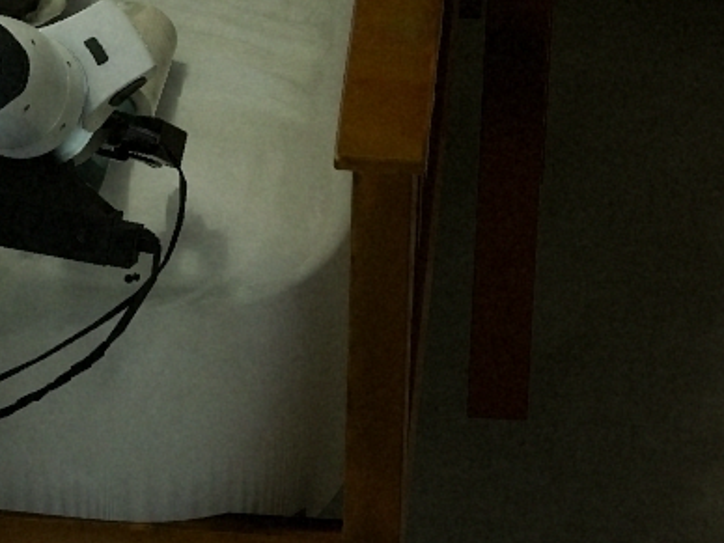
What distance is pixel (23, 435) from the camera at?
4.22 m
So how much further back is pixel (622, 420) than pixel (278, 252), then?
1.06 m
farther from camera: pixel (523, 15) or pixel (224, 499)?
Pixel (523, 15)
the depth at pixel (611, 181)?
5.56 m
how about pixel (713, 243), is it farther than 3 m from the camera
Yes
